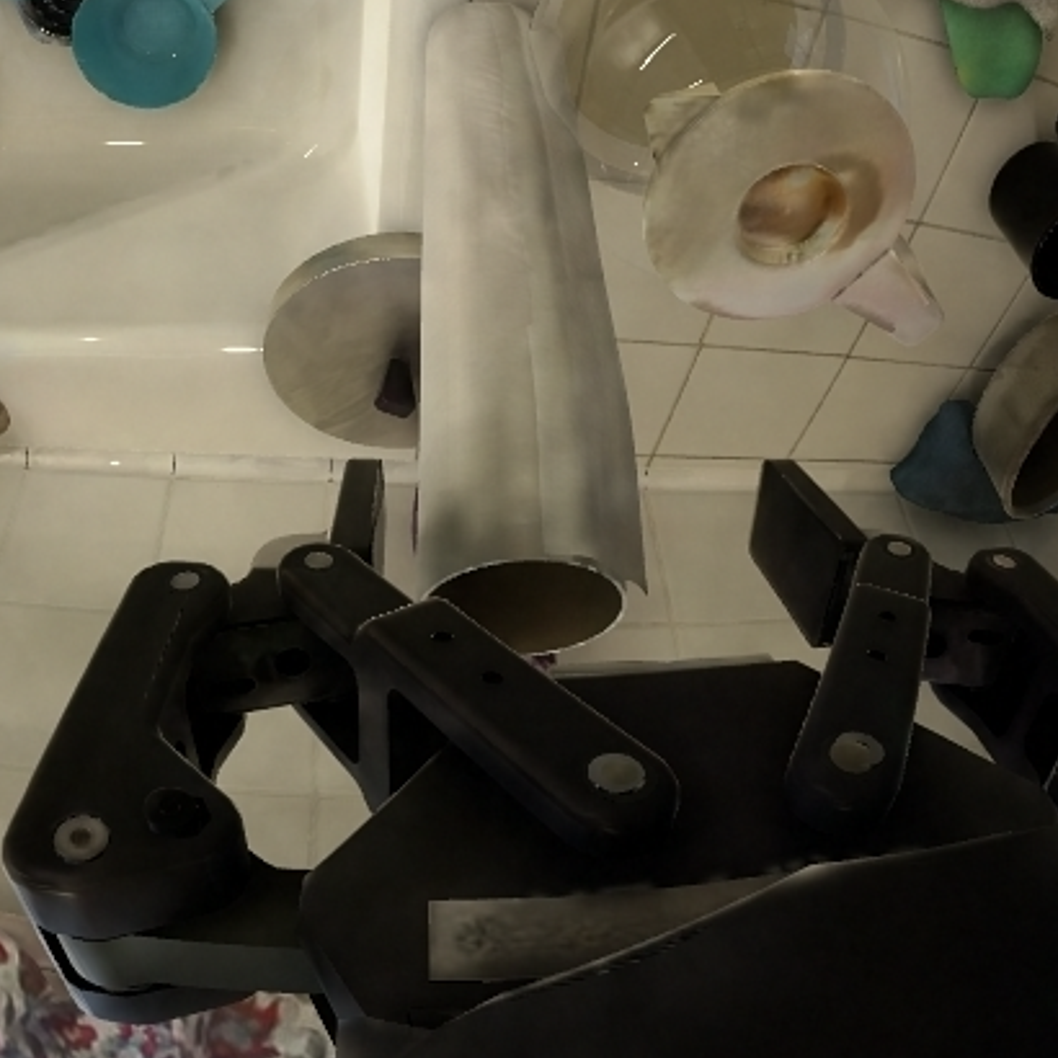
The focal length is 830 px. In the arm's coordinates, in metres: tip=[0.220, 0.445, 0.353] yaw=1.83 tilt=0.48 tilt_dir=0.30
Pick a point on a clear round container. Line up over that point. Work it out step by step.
Clear round container: at (700, 140)
Where the gripper would land: (480, 14)
Error right in the picture ≈ 0.057 m
Error up in the picture ≈ 0.018 m (measured parallel to the ground, though from here the point appears below the landing spot)
Picture right, in the arm's axes = (cos(yaw), sin(yaw)) = (cos(1.83), sin(1.83)) = (-0.256, 0.967)
Picture up, in the arm's axes = (-sin(yaw), cos(yaw)) = (-0.967, -0.256)
Move = error right × picture right + error up × picture up = 0.057 × (-0.256, 0.967) + 0.018 × (-0.967, -0.256) = (-0.032, 0.051) m
Goal = tip + move = (0.220, 0.445) + (-0.032, 0.051) = (0.188, 0.496) m
Length of the move = √((-0.032)² + 0.051²) = 0.060 m
Lined up before the move (within 0.02 m)? 0.060 ≥ 0.02, so no
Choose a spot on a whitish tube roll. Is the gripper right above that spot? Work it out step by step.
Whitish tube roll: at (514, 326)
Where the gripper would land: (480, 14)
Error right in the picture ≈ -0.008 m (measured parallel to the ground, though from here the point appears right of the landing spot)
Error up in the picture ≈ 0.007 m (measured parallel to the ground, though from here the point appears below the landing spot)
Picture right, in the arm's axes = (cos(yaw), sin(yaw)) = (cos(1.83), sin(1.83)) = (-0.256, 0.967)
Picture up, in the arm's axes = (-sin(yaw), cos(yaw)) = (-0.967, -0.256)
Move = error right × picture right + error up × picture up = -0.008 × (-0.256, 0.967) + 0.007 × (-0.967, -0.256) = (-0.005, -0.010) m
Goal = tip + move = (0.220, 0.445) + (-0.005, -0.010) = (0.215, 0.435) m
Length of the move = √((-0.005)² + (-0.010)²) = 0.011 m
Lined up (within 0.02 m)? 0.011 < 0.02, so yes
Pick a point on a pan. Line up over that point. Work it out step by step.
Pan: at (1028, 424)
Where the gripper would land: (480, 14)
Error right in the picture ≈ 0.365 m
Error up in the picture ≈ -0.191 m
Picture right, in the arm's axes = (cos(yaw), sin(yaw)) = (cos(1.83), sin(1.83)) = (-0.256, 0.967)
Picture up, in the arm's axes = (-sin(yaw), cos(yaw)) = (-0.967, -0.256)
Move = error right × picture right + error up × picture up = 0.365 × (-0.256, 0.967) + (-0.191) × (-0.967, -0.256) = (0.091, 0.402) m
Goal = tip + move = (0.220, 0.445) + (0.091, 0.402) = (0.311, 0.847) m
Length of the move = √(0.091² + 0.402²) = 0.412 m
Lined up before the move (within 0.02 m)? 0.412 ≥ 0.02, so no
